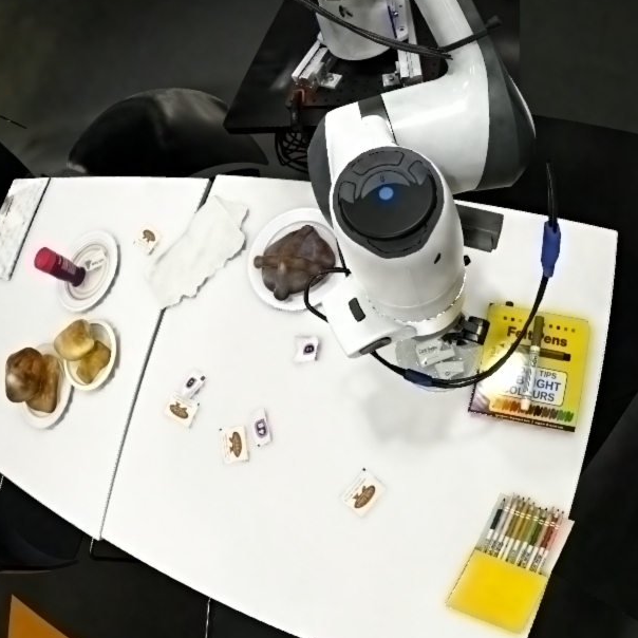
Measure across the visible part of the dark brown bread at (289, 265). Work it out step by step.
Real size ~ 12.6 cm
Edge pixels: (264, 284), (324, 239)
Apparent size = sqrt((324 - 264)**2 + (284 - 239)**2) = 75 px
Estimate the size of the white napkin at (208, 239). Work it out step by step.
Real size ~ 23.8 cm
Edge pixels: (155, 293), (242, 206)
Apparent size = sqrt((242 - 155)**2 + (293 - 206)**2) = 123 px
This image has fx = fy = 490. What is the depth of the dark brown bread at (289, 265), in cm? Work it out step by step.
Depth = focal length * real size / apparent size = 490 * 12.6 / 75 = 82.3 cm
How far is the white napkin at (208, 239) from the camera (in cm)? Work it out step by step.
Depth = focal length * real size / apparent size = 490 * 23.8 / 123 = 94.8 cm
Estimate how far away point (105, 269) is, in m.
0.960
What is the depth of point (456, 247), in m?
0.309
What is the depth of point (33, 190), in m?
1.128
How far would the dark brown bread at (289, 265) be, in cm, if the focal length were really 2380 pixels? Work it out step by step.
Depth = focal length * real size / apparent size = 2380 * 12.6 / 75 = 399.8 cm
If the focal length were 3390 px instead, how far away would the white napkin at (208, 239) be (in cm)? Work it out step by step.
Depth = focal length * real size / apparent size = 3390 * 23.8 / 123 = 656.0 cm
